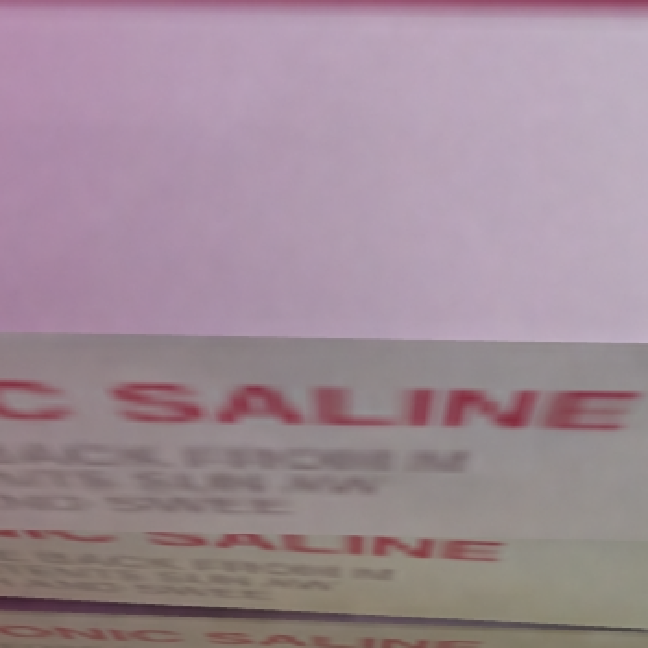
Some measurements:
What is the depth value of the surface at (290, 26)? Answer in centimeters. 4.6
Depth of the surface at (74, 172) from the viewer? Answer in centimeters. 4.4
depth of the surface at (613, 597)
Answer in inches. 3.0
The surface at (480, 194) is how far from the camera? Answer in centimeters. 4.3
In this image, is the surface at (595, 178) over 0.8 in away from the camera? yes
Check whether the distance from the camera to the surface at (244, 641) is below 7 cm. no
